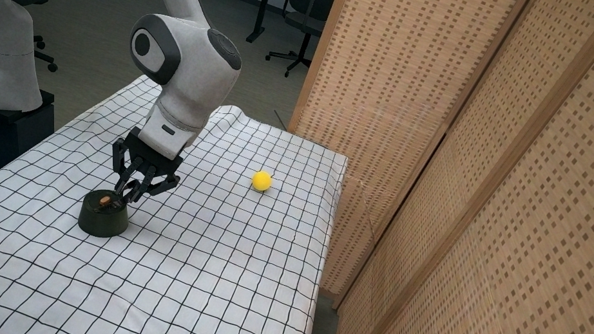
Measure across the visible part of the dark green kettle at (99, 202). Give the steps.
True size ≈ 8.4 cm
Endpoints: (84, 198), (127, 211)
Apparent size = √((127 − 84)² + (211 − 198)²) = 45 px
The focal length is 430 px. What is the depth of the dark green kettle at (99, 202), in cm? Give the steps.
Distance = focal length × true size ÷ apparent size = 430 × 8.4 ÷ 45 = 80.3 cm
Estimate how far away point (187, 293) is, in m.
0.797
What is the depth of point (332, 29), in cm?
130.9
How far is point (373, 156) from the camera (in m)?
1.488
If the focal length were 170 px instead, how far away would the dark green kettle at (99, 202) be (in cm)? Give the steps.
Distance = focal length × true size ÷ apparent size = 170 × 8.4 ÷ 45 = 31.7 cm
